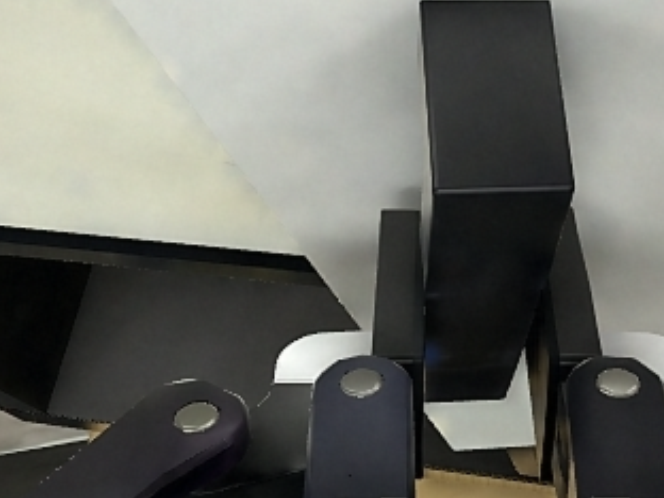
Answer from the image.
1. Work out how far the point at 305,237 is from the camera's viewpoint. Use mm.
206 mm
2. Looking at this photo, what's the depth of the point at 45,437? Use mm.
1827 mm
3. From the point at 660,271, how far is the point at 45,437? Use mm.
1711 mm
